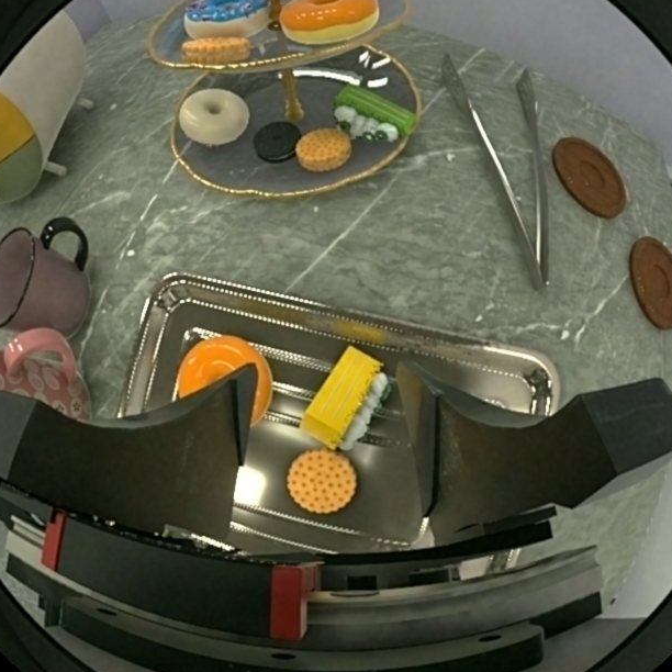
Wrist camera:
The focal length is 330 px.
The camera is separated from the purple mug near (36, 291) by eighteen centimetres.
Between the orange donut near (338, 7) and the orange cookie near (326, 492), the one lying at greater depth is the orange cookie.
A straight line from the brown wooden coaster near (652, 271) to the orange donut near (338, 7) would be thirty-nine centimetres long.
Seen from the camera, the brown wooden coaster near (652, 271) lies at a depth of twenty-five centimetres.
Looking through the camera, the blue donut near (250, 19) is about fifteen centimetres away.
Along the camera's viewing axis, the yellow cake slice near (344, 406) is twenty centimetres out.
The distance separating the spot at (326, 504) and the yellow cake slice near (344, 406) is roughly eight centimetres.
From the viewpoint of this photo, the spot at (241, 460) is thirteen centimetres away.
